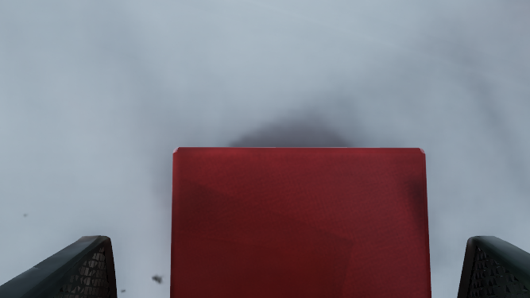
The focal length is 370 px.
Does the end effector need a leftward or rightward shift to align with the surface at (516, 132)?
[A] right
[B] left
[A]
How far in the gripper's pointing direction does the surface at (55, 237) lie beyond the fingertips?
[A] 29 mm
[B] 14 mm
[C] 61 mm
[A]
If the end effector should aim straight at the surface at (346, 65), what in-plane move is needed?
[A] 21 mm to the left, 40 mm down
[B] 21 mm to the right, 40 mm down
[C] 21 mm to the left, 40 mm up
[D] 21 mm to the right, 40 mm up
[D]
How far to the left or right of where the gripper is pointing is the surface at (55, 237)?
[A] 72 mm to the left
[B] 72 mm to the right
[A]
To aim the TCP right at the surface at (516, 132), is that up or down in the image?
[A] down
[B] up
[B]
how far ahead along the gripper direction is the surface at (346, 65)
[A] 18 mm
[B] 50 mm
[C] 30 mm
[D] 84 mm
[B]
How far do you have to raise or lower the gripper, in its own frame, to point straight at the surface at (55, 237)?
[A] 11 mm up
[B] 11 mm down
[B]
